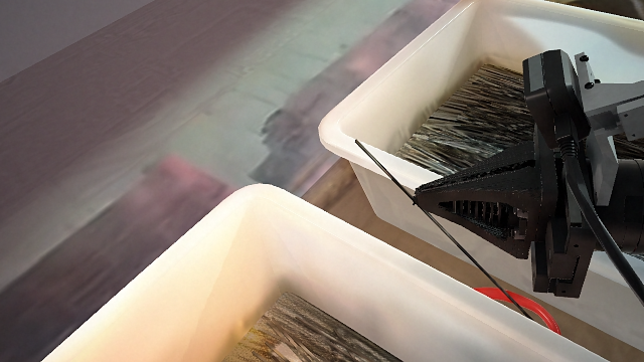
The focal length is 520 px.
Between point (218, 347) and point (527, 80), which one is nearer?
point (527, 80)

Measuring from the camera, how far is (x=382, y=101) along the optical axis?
54.3 centimetres

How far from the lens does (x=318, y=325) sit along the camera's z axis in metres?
0.475

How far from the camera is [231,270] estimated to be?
45.9 cm

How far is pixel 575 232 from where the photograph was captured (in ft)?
0.910

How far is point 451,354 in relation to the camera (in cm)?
38.2

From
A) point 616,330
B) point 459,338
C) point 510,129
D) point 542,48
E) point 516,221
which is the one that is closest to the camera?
point 516,221

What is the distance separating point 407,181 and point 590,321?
197 mm

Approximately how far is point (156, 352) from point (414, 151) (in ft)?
1.069

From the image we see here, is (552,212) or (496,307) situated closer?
(552,212)

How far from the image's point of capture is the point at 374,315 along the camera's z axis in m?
0.426

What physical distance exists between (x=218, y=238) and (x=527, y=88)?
27.2cm

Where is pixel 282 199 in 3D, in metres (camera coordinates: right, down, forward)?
(-0.033, 0.016, 0.441)

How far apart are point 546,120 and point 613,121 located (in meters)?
0.031

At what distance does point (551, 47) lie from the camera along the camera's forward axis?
0.601m

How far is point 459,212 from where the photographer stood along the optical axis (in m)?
0.350

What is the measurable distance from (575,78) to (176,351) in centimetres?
35.7

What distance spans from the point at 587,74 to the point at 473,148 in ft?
0.937

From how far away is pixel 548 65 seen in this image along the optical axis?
278mm

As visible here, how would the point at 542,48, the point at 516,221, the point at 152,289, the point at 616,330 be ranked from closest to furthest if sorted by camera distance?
the point at 516,221, the point at 152,289, the point at 616,330, the point at 542,48

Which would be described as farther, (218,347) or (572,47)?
(572,47)

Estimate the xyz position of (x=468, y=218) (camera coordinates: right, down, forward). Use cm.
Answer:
(9.7, 2.5, 34.8)

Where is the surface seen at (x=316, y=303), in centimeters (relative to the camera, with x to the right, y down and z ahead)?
(-0.5, 11.3, 48.6)
